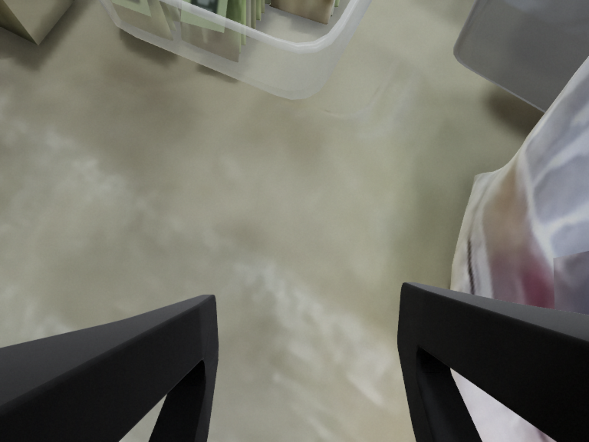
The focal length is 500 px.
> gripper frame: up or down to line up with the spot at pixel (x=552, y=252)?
Down
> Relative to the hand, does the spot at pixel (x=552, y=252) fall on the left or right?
Right
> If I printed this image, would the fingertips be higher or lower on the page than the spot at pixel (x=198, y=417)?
Higher
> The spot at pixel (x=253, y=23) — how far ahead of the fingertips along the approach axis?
Roughly 9.1 inches
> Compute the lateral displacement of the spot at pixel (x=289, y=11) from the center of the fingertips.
Left: 0.2 inches
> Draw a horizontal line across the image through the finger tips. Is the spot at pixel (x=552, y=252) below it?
No
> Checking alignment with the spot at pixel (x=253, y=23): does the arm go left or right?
Left
